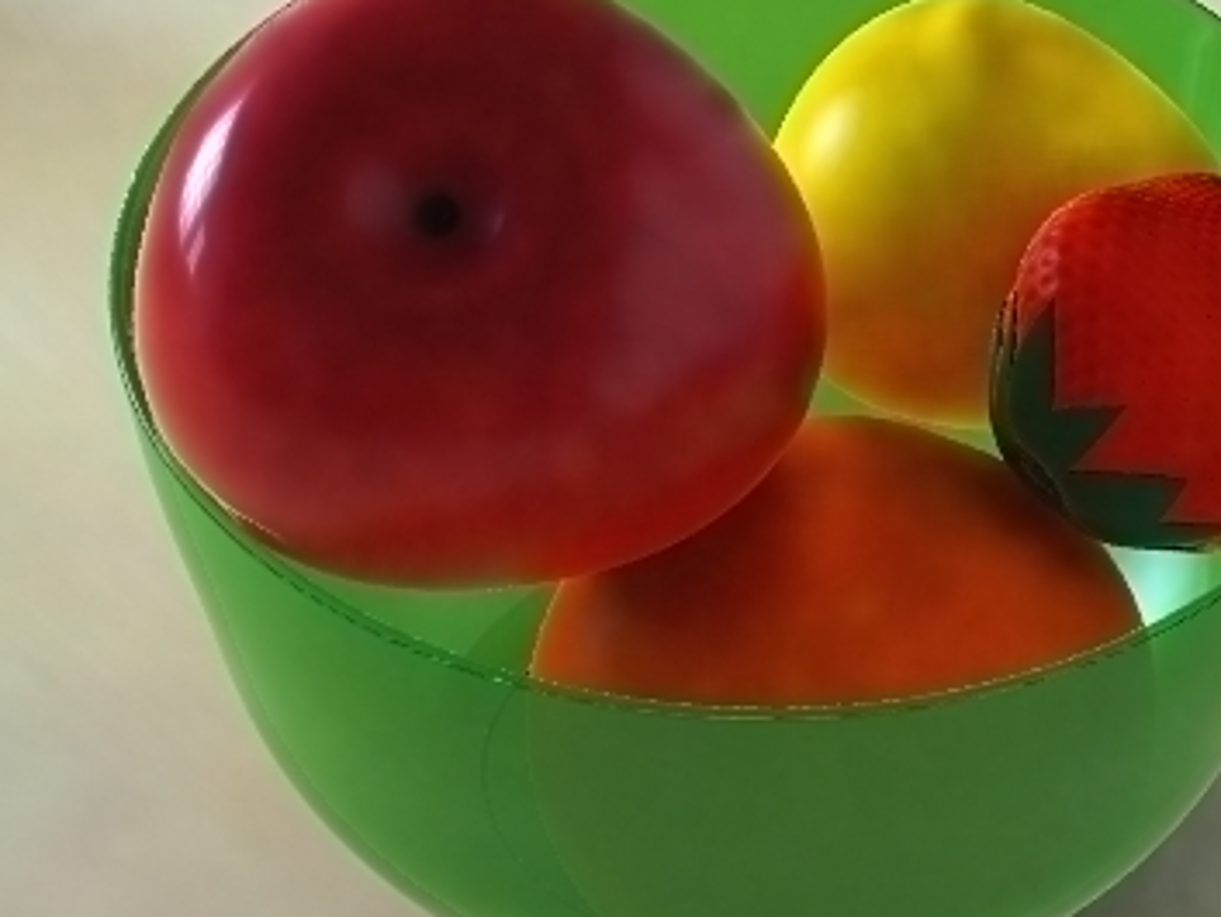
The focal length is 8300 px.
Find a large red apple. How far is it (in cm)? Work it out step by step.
Position in the image: (506, 288)
Endpoints: (135, 275), (826, 275)
Size in pixels = 826 - 135 = 691 px
Real size ≈ 7.9 cm
Distance = focal length * real size / size in pixels = 8300 * 7.9 / 691 = 94.9 cm
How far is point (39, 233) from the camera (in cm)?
112.3
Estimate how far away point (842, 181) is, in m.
0.998
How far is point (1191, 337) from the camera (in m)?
0.962
